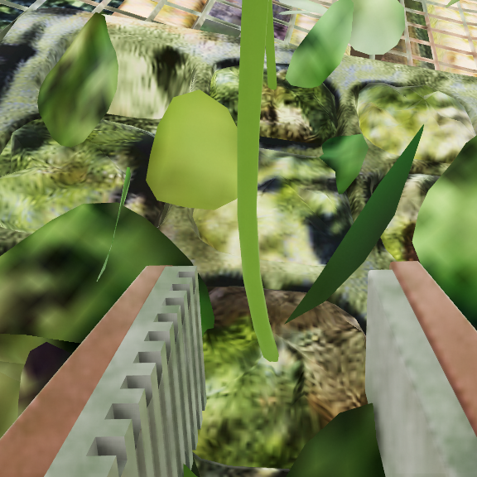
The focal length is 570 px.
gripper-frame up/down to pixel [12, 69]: up 3.2 centimetres
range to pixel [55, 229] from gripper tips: 5.0 centimetres
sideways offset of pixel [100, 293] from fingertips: left 3.1 centimetres
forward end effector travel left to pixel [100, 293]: 1.9 centimetres
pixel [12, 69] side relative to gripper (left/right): left
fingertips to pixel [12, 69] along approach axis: 8.2 centimetres
